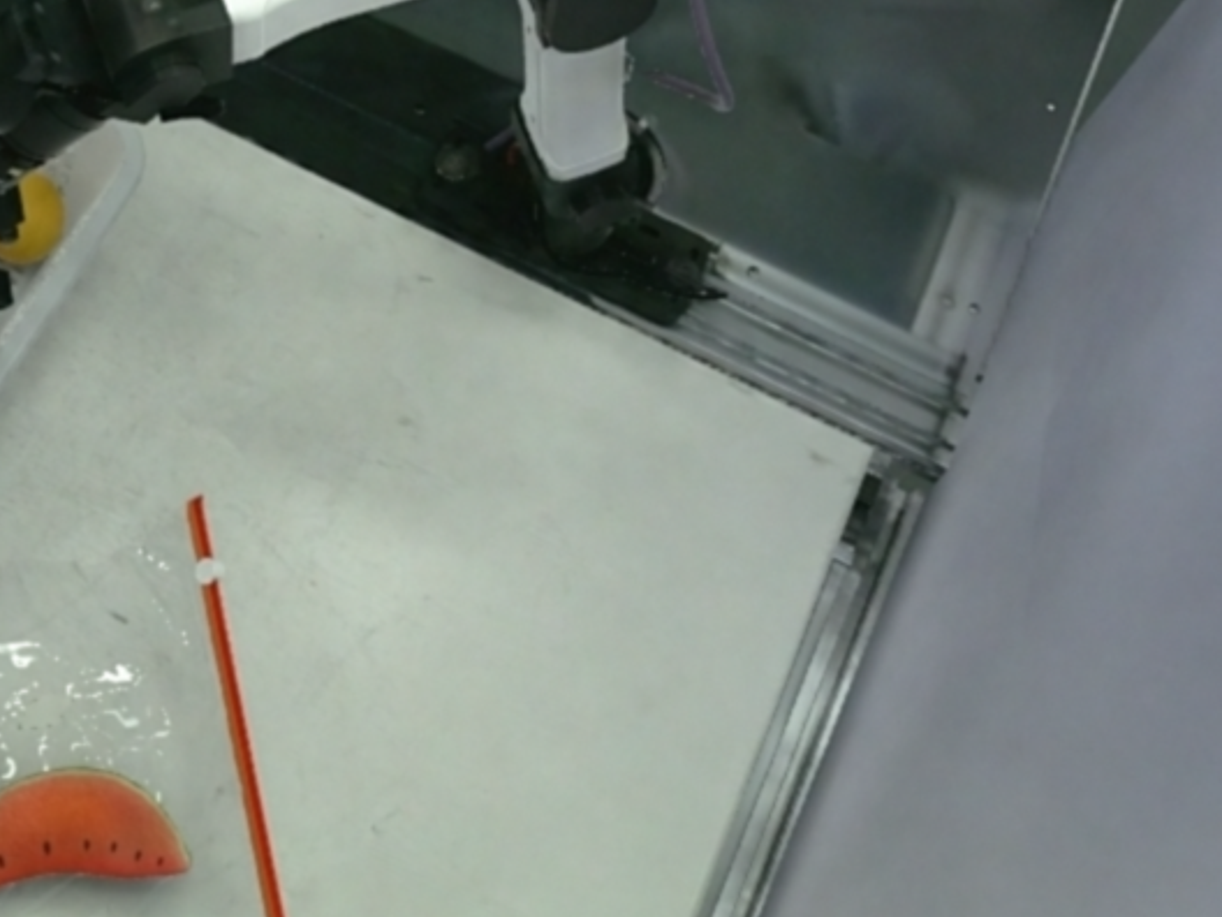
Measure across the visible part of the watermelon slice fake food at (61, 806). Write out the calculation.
Actual span: about 6.0 cm
Edges: (58, 769), (67, 872)
Span in pixels = sqrt((67 - 58)^2 + (872 - 769)^2) = 103 px
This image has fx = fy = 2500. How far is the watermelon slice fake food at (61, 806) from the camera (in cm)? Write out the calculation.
Depth = focal length * actual span / span in pixels = 2500 * 6.0 / 103 = 145.6 cm
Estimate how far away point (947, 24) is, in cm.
186.3
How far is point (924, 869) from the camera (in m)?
1.23
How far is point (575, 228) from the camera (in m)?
1.68
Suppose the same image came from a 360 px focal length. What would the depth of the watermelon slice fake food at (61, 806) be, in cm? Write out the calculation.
Depth = focal length * actual span / span in pixels = 360 * 6.0 / 103 = 21.0 cm
